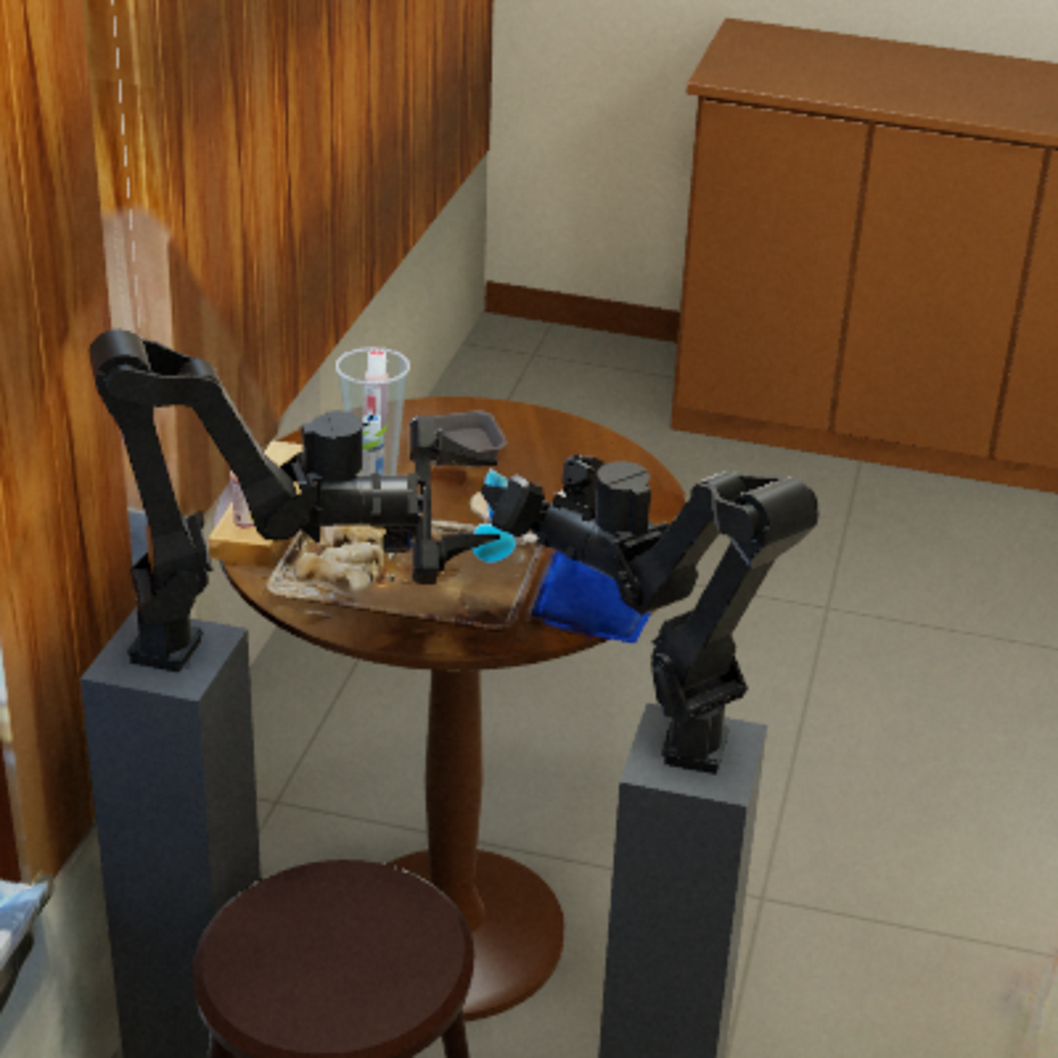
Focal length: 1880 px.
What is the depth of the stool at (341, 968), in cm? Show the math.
Actual span ≈ 31.8 cm
Edges: (193, 968), (473, 968)
Apparent span = 473 - 193 = 280 px
Depth = focal length · actual span / apparent span = 1880 · 31.8 / 280 = 213.5 cm
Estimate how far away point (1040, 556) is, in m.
3.838
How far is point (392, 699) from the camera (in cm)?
329.3
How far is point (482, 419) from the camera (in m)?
2.620
